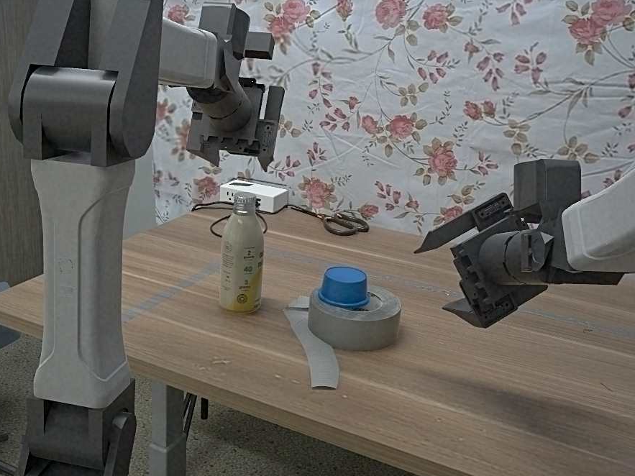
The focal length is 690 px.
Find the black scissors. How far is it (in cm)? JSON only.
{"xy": [339, 222], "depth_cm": 149.4}
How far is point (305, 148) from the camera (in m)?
1.541
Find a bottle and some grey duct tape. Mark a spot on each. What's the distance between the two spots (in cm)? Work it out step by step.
Bottle: at (241, 231), depth ≈ 102.2 cm
Grey duct tape: at (379, 318), depth ≈ 96.1 cm
Offset in the image plane ≈ 22.8 cm
Depth offset = 102.2 - 96.1 = 6.1 cm
Total distance = sqrt(offset in the image plane^2 + depth offset^2) = sqrt(22.8^2 + 6.1^2) = 23.6 cm
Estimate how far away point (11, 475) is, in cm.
194.6
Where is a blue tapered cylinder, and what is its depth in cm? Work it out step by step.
Location: (341, 287)
Opposite edges: (322, 285), (367, 285)
Span in the image = 367 - 322 = 45 px
Real span ≈ 6.5 cm
Distance from the camera = focal length * real span / span in the image = 690 * 6.5 / 45 = 99.7 cm
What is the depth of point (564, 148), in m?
1.302
